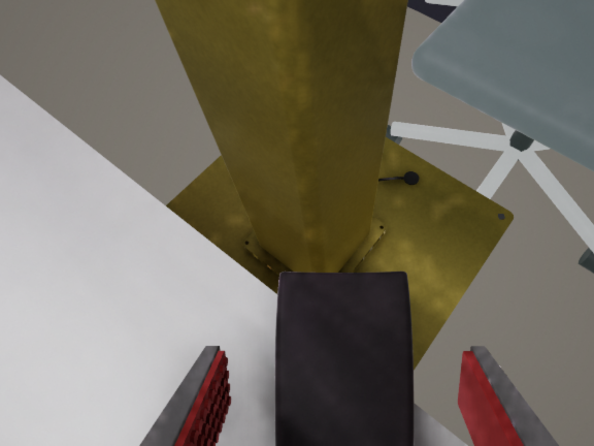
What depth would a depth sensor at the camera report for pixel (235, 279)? 19 centimetres.
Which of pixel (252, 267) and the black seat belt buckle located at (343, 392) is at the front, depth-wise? The black seat belt buckle located at (343, 392).
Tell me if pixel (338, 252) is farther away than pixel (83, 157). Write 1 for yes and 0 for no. 1
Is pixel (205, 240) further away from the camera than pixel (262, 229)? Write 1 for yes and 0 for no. 0
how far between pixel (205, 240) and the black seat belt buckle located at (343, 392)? 10 centimetres.
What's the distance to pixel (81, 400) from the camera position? 18 centimetres.
